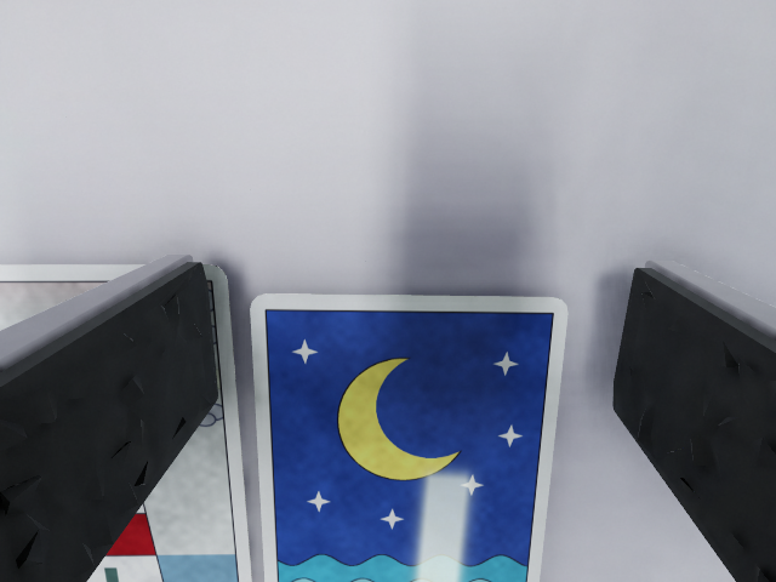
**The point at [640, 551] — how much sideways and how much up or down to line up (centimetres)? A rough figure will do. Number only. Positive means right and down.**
[5, 5]

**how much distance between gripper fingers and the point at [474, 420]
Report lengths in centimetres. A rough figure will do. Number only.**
3

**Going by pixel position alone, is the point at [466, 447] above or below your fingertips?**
below

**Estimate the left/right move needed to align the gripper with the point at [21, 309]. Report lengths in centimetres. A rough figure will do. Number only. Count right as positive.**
-7

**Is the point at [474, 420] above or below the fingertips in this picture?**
below

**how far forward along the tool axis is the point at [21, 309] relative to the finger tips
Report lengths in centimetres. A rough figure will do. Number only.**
1

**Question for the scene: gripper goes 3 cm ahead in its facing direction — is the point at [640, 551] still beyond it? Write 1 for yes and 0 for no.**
0

